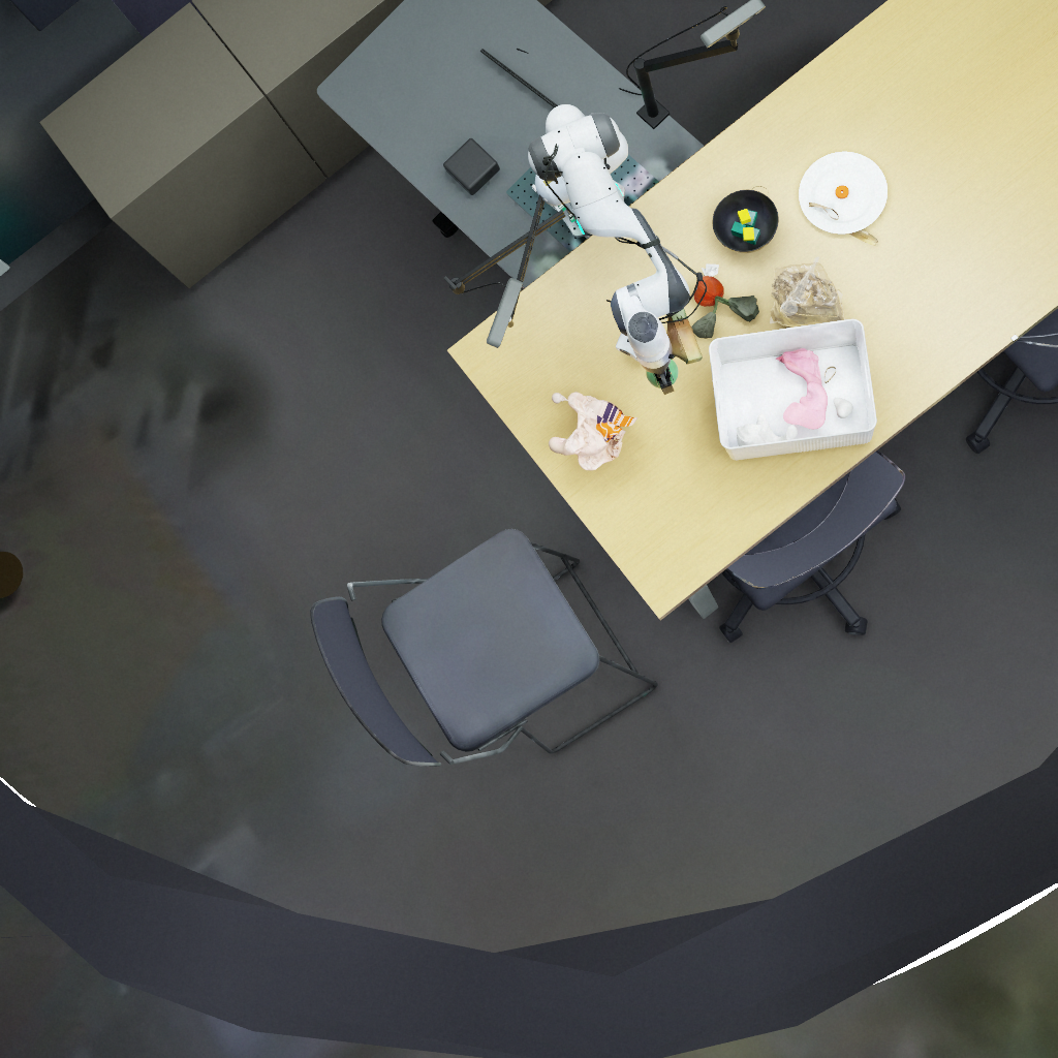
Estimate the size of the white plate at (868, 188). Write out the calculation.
Real size ≈ 22.6 cm
Edges: (798, 192), (887, 192)
Apparent size = 887 − 798 = 89 px
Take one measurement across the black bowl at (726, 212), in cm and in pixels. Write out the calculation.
Real size ≈ 17.0 cm
Edges: (722, 244), (769, 197)
Apparent size = √((769 − 722)² + (244 − 197)²) = 66 px
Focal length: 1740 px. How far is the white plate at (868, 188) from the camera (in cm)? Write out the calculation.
Distance from the camera = focal length × real size ÷ apparent size = 1740 × 22.6 ÷ 89 = 441.8 cm
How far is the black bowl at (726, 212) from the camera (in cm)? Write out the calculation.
Distance from the camera = focal length × real size ÷ apparent size = 1740 × 17.0 ÷ 66 = 448.2 cm
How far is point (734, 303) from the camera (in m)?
4.478
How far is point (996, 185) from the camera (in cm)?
445.3
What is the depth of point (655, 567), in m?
4.416
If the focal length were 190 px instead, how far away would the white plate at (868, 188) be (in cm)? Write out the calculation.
Distance from the camera = focal length × real size ÷ apparent size = 190 × 22.6 ÷ 89 = 48.2 cm
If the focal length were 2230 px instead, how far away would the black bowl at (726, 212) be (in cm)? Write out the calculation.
Distance from the camera = focal length × real size ÷ apparent size = 2230 × 17.0 ÷ 66 = 574.4 cm
